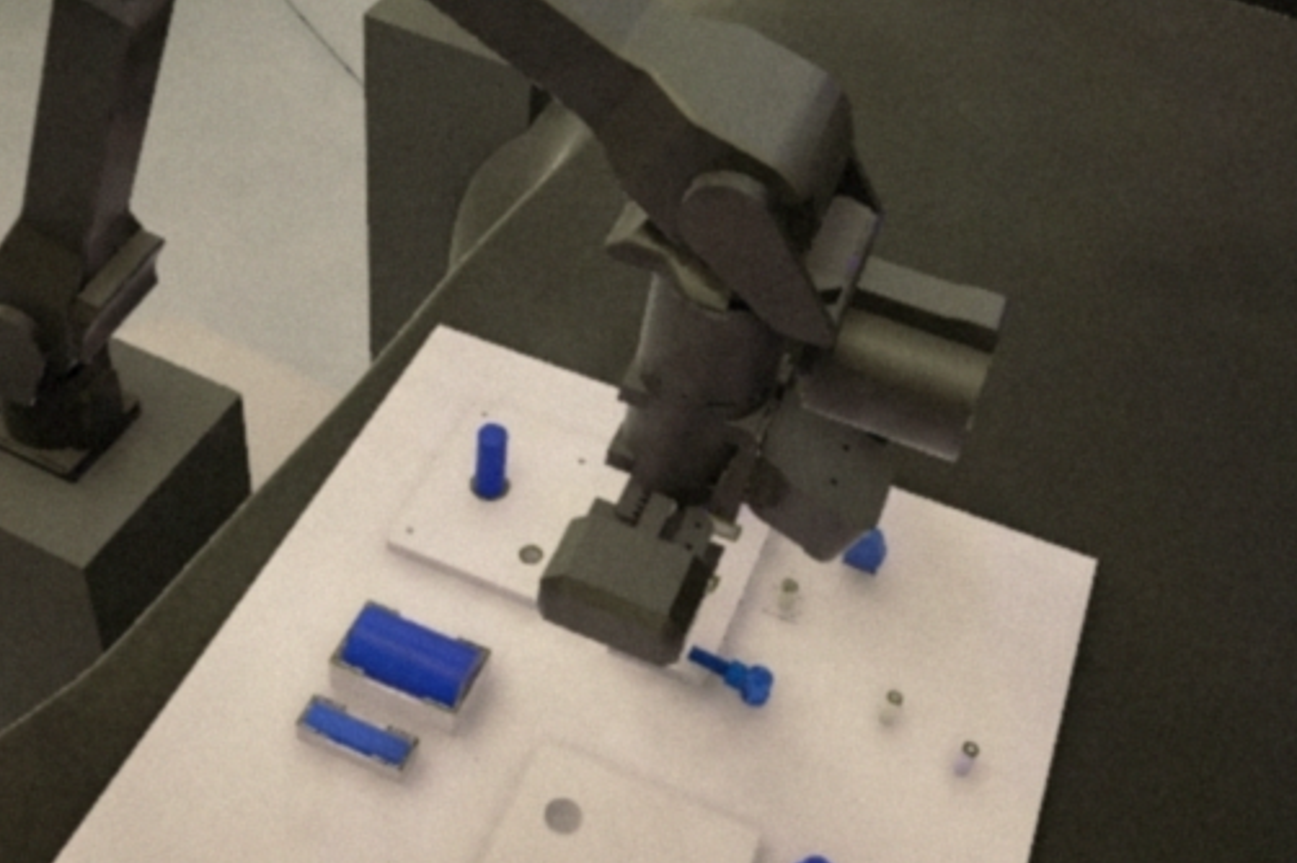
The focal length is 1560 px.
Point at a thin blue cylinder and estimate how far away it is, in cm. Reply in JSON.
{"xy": [370, 735], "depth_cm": 70.5}
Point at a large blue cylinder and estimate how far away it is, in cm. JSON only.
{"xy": [383, 639], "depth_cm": 72.2}
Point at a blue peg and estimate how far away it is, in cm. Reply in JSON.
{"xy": [484, 450], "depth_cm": 78.9}
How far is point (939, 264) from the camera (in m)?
0.989
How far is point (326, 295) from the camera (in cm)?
201.2
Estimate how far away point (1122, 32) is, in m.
1.191
